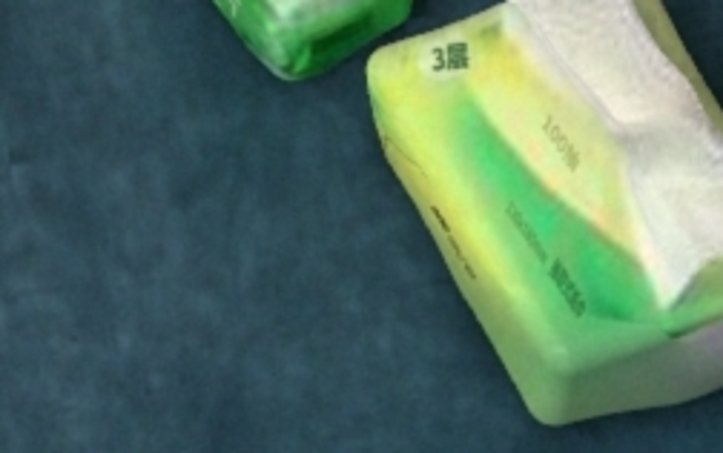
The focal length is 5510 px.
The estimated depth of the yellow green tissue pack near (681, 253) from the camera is 6 ft.
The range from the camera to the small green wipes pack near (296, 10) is 6 ft.
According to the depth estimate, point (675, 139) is 6 ft from the camera.
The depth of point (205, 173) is 6 ft.
